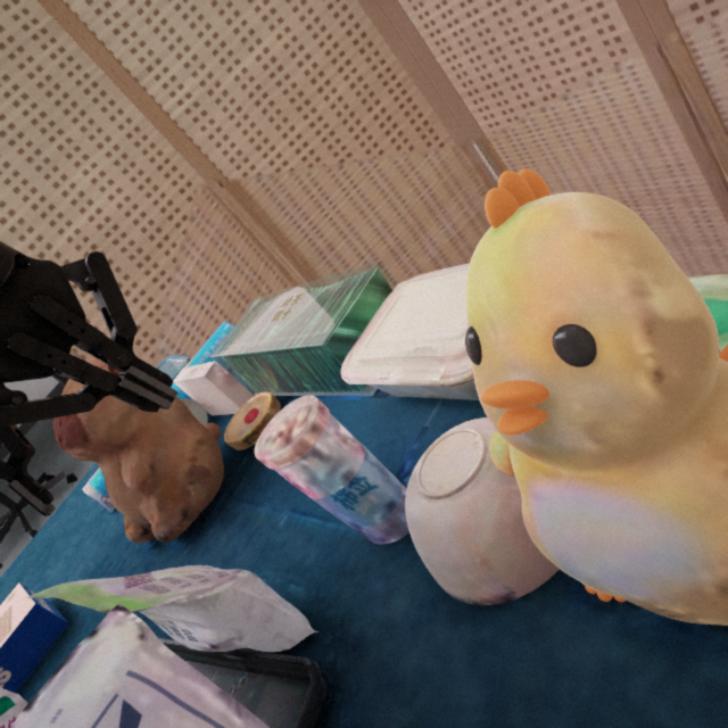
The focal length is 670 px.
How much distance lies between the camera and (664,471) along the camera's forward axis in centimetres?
24.5

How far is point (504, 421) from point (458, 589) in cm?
17.8

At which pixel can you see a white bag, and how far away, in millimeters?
(205, 609), 412 millimeters

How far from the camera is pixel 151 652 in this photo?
13.45 inches

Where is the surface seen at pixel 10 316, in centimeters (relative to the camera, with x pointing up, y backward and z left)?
(2.8, -40.4, 21.2)

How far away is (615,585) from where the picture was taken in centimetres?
27.3

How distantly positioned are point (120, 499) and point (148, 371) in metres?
0.286

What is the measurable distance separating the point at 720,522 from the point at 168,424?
1.765 ft

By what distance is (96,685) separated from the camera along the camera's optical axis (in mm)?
327

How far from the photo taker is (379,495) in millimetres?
452

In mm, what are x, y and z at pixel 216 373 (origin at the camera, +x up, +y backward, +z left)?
(-11, -790, 173)

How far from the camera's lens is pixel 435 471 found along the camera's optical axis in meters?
0.400

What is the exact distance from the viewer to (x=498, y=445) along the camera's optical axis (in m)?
0.344

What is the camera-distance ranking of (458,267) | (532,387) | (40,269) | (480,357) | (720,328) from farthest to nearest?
1. (458,267)
2. (40,269)
3. (720,328)
4. (480,357)
5. (532,387)

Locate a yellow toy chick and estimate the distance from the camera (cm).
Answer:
(601, 418), 23.5 cm

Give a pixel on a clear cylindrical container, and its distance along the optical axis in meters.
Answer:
[338, 486], 0.440 meters

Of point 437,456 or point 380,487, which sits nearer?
point 437,456

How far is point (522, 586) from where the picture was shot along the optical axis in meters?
0.370

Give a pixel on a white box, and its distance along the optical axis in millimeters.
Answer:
(191, 380), 812 millimeters

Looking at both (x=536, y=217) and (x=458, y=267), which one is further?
(x=458, y=267)

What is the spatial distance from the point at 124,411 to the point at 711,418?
0.549 meters
